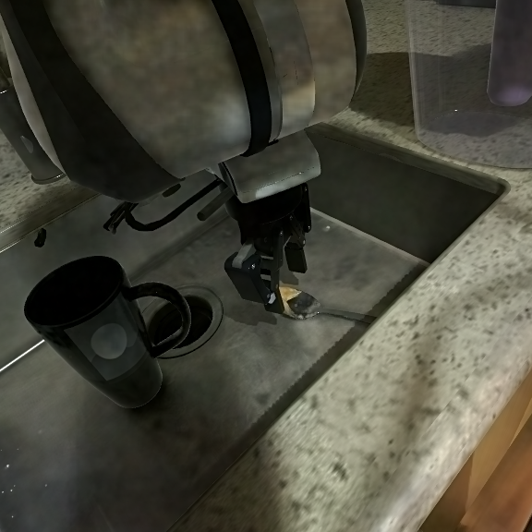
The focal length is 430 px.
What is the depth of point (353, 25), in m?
0.21
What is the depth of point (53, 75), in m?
0.16
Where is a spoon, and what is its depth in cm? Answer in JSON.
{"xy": [311, 307], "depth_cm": 52.4}
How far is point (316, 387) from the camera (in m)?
0.28
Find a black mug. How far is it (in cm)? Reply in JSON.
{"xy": [95, 318], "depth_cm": 35.9}
